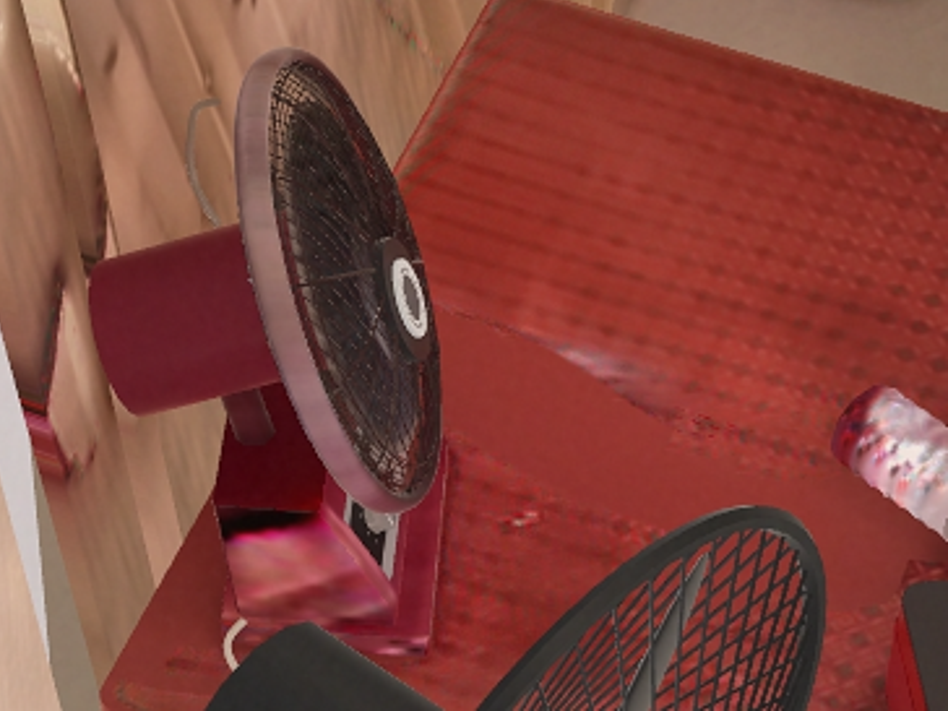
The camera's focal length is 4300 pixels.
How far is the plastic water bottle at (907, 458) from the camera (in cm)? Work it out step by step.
Actual size ~ 6.0 cm
Opposite edges: (883, 492), (936, 419)
Size in pixels = sqrt((936 - 883)**2 + (492 - 419)**2) = 90 px
Distance from the camera = focal length * actual size / size in pixels = 4300 * 6.0 / 90 = 286.7 cm
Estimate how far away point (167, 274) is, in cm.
267.8
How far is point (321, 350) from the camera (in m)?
2.560
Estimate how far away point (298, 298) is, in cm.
255.2
